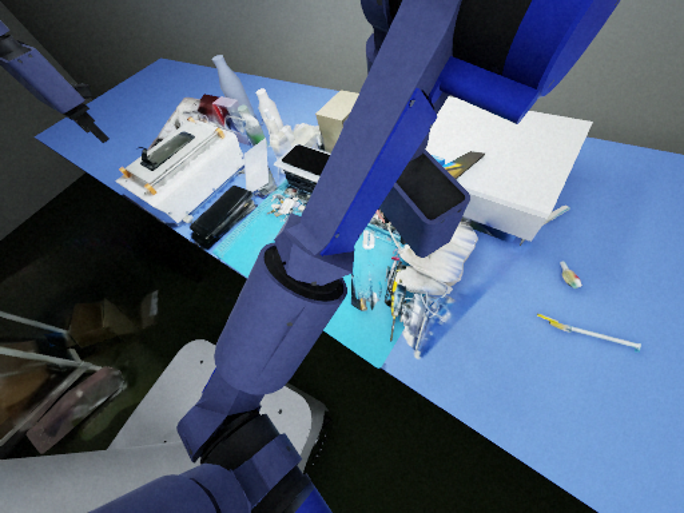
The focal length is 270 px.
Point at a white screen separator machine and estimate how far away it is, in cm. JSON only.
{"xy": [191, 168], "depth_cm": 62.6}
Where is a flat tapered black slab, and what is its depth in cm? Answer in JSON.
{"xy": [472, 159], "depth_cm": 44.3}
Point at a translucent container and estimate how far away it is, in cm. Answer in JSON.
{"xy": [277, 140], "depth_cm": 62.2}
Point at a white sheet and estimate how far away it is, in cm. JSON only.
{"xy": [258, 155], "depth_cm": 69.1}
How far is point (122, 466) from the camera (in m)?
0.535
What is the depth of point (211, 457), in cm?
21.3
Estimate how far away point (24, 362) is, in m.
1.173
